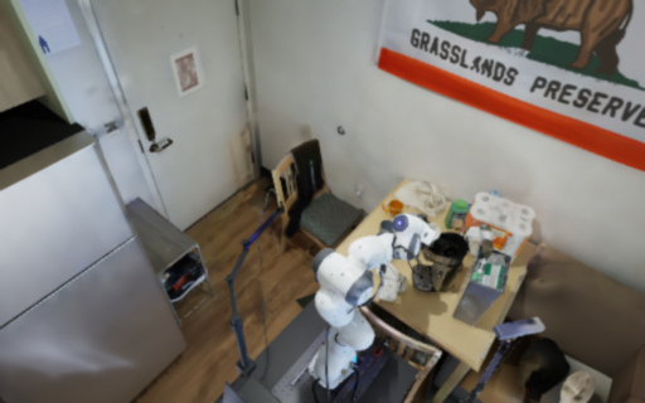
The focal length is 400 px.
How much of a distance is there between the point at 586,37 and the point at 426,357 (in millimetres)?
1676

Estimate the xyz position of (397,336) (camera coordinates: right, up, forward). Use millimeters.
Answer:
(339, -613, 1798)

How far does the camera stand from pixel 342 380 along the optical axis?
5.508 feet

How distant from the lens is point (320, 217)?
9.167 feet

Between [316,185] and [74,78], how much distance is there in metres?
1.587

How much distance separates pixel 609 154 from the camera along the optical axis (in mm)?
1802

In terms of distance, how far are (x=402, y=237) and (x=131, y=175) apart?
1.884 meters

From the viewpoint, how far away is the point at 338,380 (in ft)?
5.492

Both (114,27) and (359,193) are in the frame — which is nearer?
(114,27)

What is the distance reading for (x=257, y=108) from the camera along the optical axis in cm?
325.5

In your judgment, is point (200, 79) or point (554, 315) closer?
point (554, 315)

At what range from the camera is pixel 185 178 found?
9.679 feet

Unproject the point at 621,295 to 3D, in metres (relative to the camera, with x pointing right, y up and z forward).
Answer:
(1.523, -0.478, 2.022)

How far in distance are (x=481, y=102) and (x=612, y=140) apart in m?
0.594

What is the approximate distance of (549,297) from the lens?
2.174 m

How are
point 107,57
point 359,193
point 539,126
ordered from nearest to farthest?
1. point 539,126
2. point 107,57
3. point 359,193

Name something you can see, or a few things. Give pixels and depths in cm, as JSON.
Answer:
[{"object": "beige cloth bag", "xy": [420, 197], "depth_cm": 244.7}, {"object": "green vitamin bottle", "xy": [450, 222], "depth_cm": 233.2}, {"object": "grey bin", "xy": [476, 299], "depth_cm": 178.5}, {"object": "coffee machine", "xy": [442, 273], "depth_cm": 194.4}]

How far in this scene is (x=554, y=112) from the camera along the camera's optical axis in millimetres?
1844
